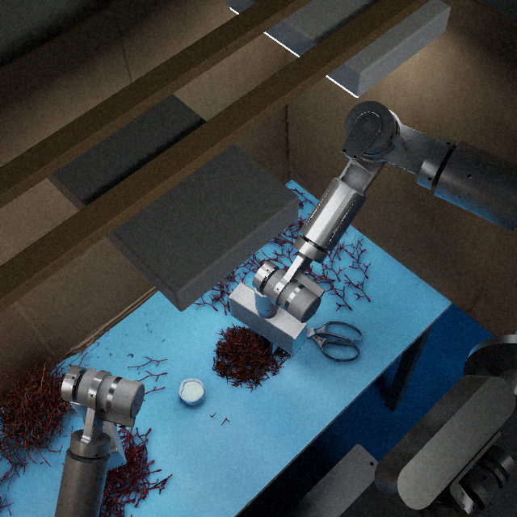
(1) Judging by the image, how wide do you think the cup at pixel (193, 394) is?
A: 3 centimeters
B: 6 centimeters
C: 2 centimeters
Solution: B
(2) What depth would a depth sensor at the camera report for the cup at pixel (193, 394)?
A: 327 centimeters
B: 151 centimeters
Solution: B
